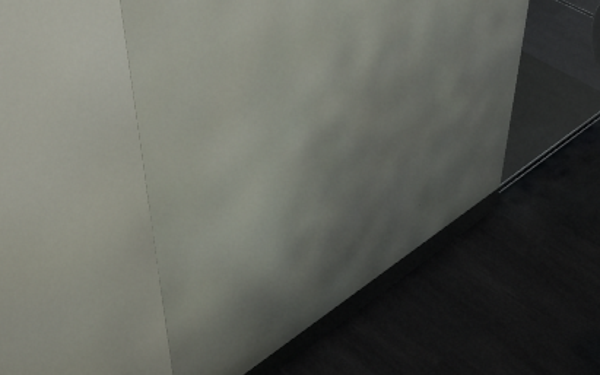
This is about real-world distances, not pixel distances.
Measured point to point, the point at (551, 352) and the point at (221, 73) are 1.6m apart.
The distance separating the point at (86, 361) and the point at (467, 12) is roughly 1.5m.
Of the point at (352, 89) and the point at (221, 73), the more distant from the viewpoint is the point at (352, 89).
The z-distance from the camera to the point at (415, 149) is 3.2m.
